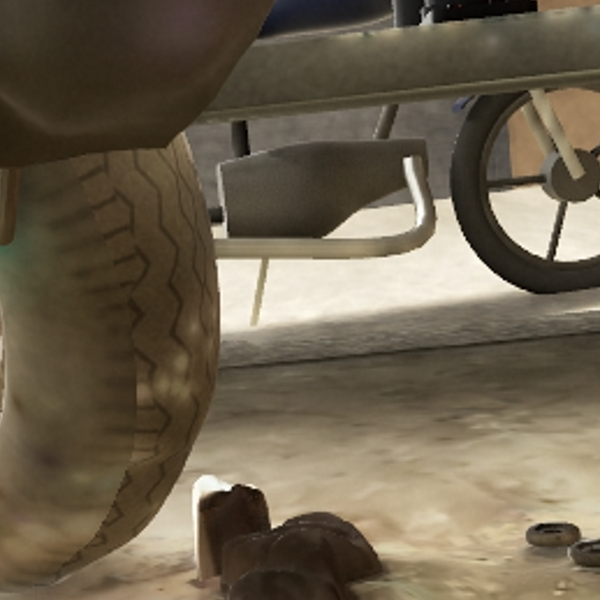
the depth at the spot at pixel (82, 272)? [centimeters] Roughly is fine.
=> It's about 56 cm away.
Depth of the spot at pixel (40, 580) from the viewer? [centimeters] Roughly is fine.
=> Close to 71 cm.
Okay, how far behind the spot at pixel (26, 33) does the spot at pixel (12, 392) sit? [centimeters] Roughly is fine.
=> 29 cm more distance.
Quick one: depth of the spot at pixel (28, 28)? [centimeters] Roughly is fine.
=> I'd say 32 cm.
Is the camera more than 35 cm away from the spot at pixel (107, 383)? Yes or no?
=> yes
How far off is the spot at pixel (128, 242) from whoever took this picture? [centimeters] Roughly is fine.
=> Approximately 57 cm.
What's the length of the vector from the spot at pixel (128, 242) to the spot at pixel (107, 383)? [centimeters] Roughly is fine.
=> Roughly 7 cm in a straight line.
